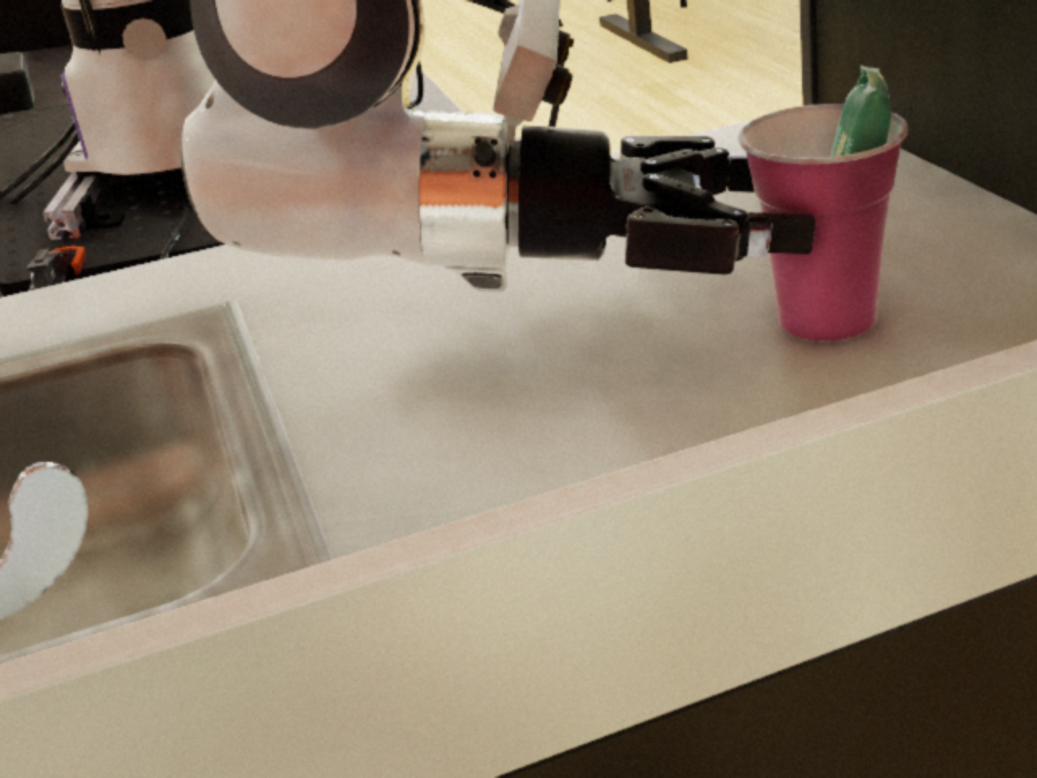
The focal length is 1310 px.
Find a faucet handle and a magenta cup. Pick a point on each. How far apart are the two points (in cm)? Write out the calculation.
Faucet handle: pixel (41, 553), depth ~ 52.4 cm
Magenta cup: pixel (778, 148), depth ~ 77.4 cm
Difference in the image plane ~ 38.5 cm
Depth difference = 77.4 - 52.4 = 25.0 cm
Total distance = sqrt(difference in the image plane**2 + depth difference**2) = sqrt(38.5**2 + 25.0**2) = 45.9 cm
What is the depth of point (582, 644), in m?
0.49
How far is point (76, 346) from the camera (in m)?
0.87
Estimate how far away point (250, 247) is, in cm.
73.1
